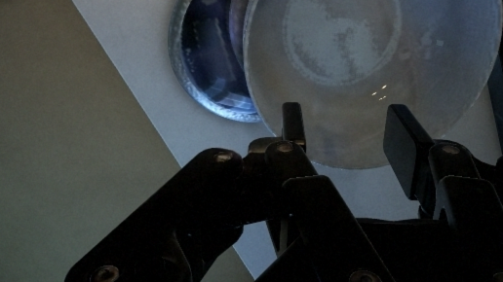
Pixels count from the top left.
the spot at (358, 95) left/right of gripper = right
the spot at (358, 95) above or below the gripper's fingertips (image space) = above
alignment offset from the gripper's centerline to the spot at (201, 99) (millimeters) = left by 89; down by 58
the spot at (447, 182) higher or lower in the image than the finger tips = lower
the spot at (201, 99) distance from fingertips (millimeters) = 204
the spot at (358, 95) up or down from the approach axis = down
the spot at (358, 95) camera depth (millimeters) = 351
